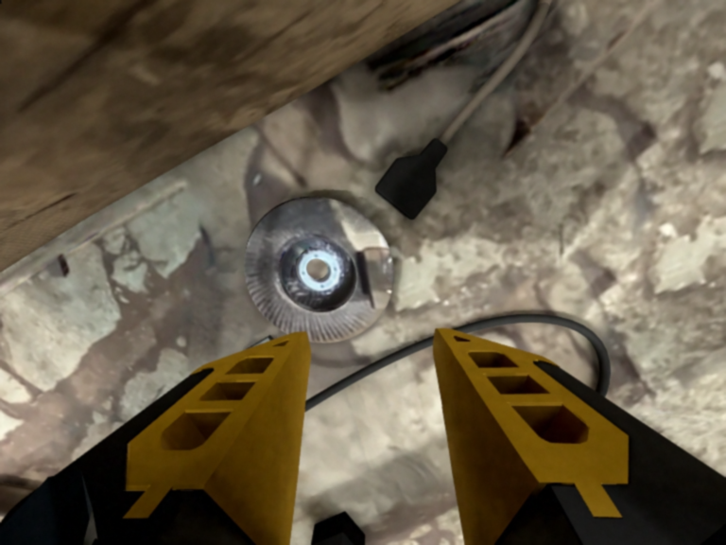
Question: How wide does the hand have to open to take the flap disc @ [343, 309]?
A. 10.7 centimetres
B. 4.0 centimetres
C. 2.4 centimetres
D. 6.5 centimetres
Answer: A.

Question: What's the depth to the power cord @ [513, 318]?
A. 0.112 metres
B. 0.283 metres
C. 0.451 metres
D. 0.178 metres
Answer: D.

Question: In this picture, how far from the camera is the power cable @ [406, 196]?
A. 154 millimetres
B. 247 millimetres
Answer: A.

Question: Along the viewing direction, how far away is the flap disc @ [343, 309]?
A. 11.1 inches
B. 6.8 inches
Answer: B.

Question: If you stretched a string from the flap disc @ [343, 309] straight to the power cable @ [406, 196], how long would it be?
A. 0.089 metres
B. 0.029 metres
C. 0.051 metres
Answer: A.

